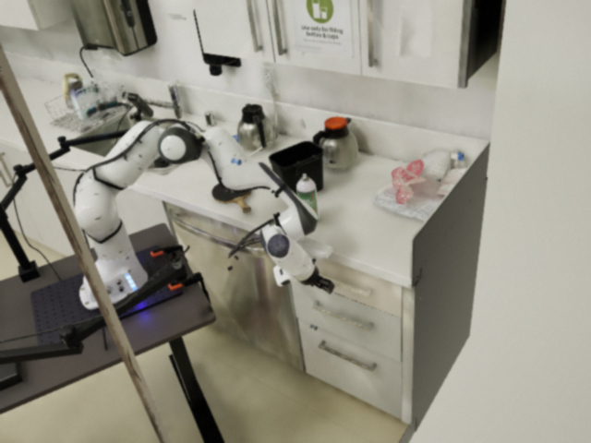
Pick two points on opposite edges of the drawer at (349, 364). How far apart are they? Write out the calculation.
Real size ~ 44.3 cm
Endpoints: (302, 341), (402, 390)
Size in the image = sqrt((402 - 302)**2 + (390 - 341)**2) = 111 px
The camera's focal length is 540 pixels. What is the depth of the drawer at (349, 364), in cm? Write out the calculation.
Distance = focal length * real size / size in the image = 540 * 44.3 / 111 = 215.5 cm
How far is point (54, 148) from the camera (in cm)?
262.7
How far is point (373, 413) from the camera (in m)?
2.229
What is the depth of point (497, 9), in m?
1.625
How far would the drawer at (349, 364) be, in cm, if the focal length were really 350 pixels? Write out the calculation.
Distance = focal length * real size / size in the image = 350 * 44.3 / 111 = 139.7 cm
